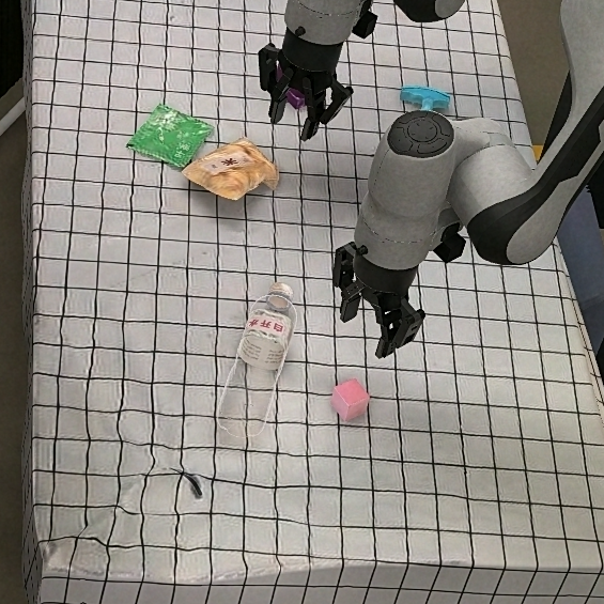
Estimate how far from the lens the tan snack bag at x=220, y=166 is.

2.37 m

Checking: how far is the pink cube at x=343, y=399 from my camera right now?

2.15 m

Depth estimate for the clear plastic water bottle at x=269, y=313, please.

2.19 m

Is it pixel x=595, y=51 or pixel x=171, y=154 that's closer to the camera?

Pixel x=595, y=51

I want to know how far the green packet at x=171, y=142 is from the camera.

2.43 m

